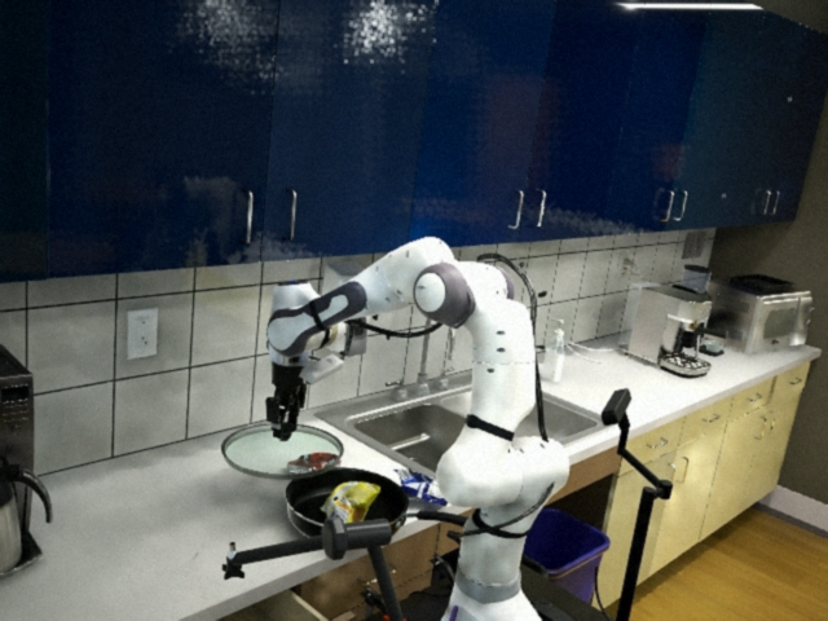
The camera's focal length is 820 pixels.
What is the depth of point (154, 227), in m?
1.496
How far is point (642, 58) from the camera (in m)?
2.534
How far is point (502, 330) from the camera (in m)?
1.380
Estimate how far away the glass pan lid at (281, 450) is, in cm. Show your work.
Real size ≈ 27.3 cm
Edge pixels: (221, 450), (343, 450)
Size in pixels = 343 - 221 = 122 px
Depth = focal length * real size / size in pixels = 820 * 27.3 / 122 = 183.5 cm
